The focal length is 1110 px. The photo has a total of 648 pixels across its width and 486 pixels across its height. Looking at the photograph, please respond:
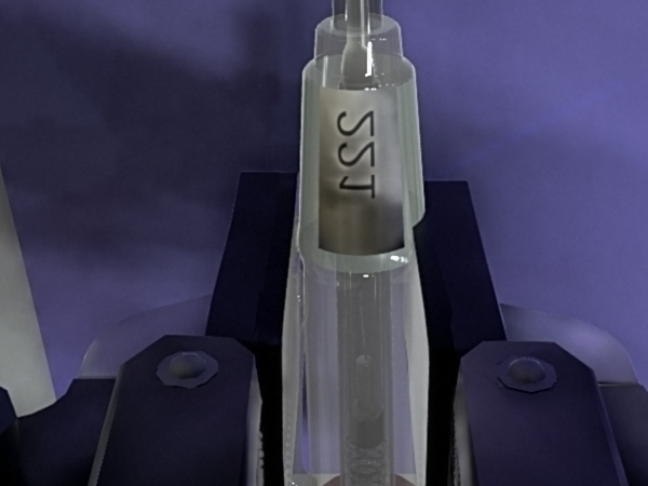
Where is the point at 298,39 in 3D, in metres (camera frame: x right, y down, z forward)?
(-0.003, -0.024, 0.132)

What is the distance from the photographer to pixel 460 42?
13.2cm

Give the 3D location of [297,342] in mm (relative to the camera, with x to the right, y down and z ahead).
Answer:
(-3, 11, 125)

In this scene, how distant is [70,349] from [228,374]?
78mm

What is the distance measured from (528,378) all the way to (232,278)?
0.106 feet

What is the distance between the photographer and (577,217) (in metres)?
0.15

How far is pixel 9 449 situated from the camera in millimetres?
88

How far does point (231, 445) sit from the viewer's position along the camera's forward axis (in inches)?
3.33

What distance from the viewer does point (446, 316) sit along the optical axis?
0.10m

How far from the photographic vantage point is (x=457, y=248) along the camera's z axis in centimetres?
11.6

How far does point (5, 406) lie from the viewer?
0.09 meters

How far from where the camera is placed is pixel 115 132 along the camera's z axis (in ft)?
0.46

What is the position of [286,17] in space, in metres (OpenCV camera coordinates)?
(-0.004, -0.027, 0.130)

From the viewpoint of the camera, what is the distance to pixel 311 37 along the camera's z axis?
13.2 centimetres

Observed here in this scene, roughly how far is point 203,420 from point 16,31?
65 millimetres
